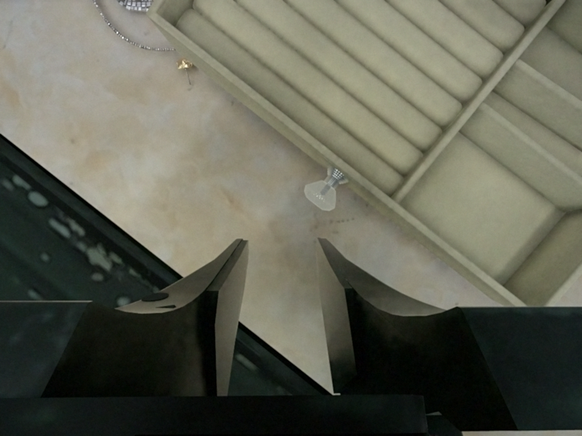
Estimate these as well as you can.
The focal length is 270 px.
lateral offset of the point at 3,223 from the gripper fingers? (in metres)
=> Estimate: 0.202 m left.
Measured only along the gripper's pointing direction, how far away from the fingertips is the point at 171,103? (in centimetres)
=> Around 9.7 cm to go.
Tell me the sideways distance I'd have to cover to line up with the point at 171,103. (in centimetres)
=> I'd say 7.8 cm left.
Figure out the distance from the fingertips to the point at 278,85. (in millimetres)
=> I estimate 74 mm.
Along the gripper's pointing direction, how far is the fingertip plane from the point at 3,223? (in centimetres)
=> 3.5 cm or so.
